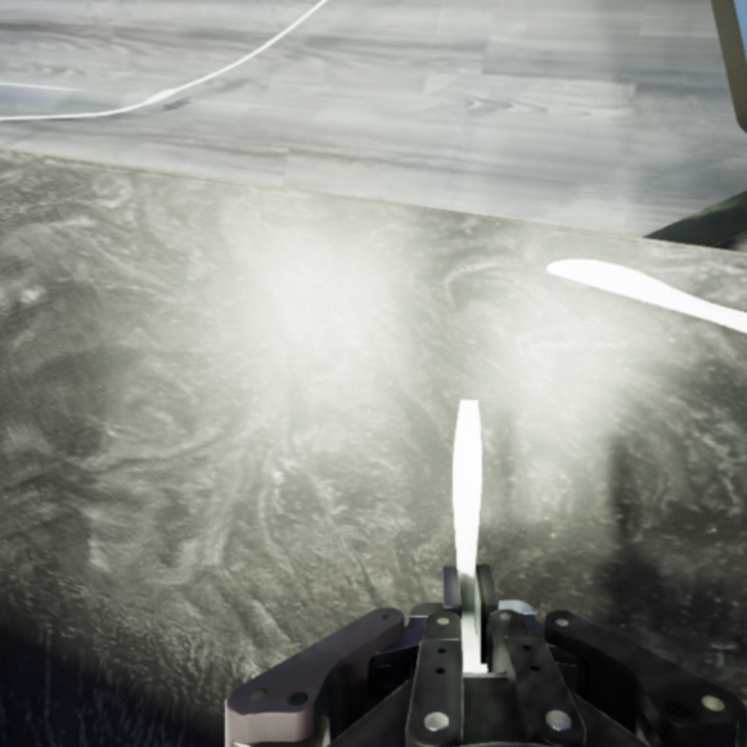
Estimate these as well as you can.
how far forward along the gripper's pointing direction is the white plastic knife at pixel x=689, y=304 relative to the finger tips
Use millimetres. 70 millimetres
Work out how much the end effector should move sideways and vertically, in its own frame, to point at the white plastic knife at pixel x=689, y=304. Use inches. right 5.2 inches / up 5.3 inches
